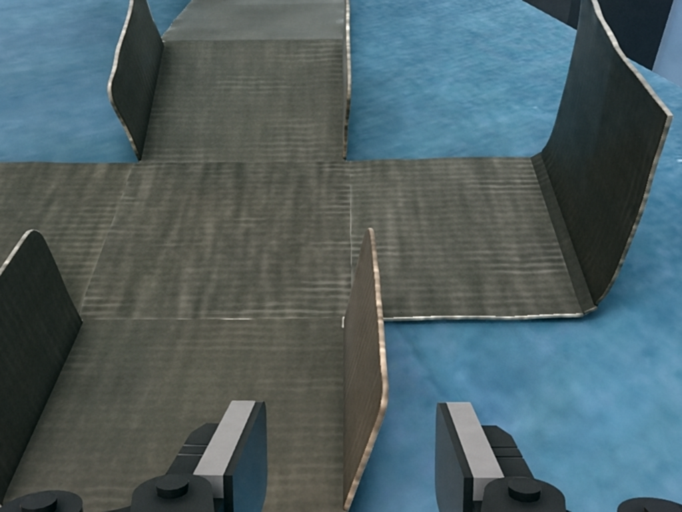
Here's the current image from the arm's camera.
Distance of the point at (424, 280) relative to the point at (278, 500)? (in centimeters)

Looks like 11.0 centimeters.

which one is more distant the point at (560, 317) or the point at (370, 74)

The point at (370, 74) is further.

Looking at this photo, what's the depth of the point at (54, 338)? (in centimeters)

The point at (54, 338) sits about 24.4 centimeters away.

